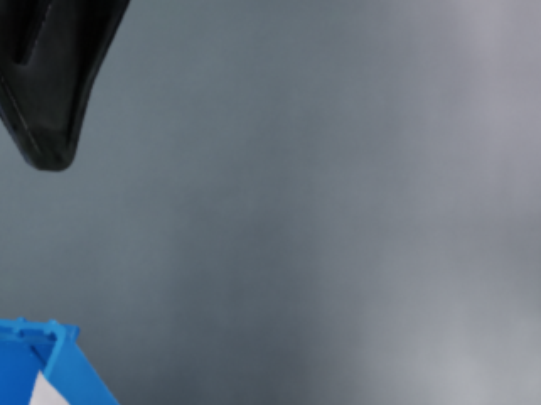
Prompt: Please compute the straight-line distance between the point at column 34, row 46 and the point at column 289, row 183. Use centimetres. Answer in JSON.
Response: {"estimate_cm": 23.5}

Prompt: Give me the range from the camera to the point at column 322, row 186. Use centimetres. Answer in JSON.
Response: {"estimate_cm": 60.9}

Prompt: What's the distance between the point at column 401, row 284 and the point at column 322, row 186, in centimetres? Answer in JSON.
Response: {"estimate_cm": 6.4}

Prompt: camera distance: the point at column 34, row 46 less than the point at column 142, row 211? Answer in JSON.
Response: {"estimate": true}

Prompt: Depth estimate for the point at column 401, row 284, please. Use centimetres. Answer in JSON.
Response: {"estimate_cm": 56.6}

